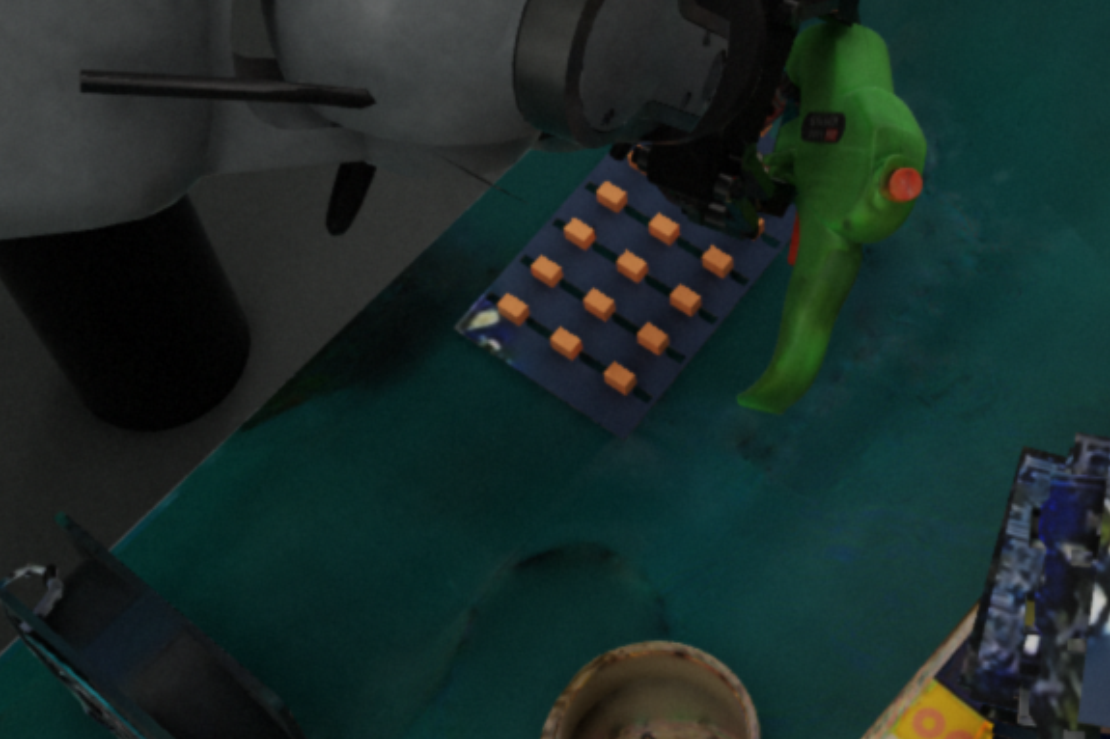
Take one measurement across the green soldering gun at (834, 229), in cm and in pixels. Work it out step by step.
True span ≈ 12.6 cm
Edge pixels: (825, 354), (851, 27)
Span in the image = √((851 - 825)² + (354 - 27)²) = 328 px
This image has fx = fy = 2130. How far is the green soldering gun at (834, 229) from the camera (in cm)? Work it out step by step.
Distance from the camera = focal length × true span / span in the image = 2130 × 12.6 / 328 = 81.8 cm
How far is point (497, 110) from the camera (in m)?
0.537
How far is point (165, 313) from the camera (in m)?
1.381
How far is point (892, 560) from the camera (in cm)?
89.6
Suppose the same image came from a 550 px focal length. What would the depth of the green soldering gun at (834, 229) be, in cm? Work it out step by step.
Distance from the camera = focal length × true span / span in the image = 550 × 12.6 / 328 = 21.1 cm
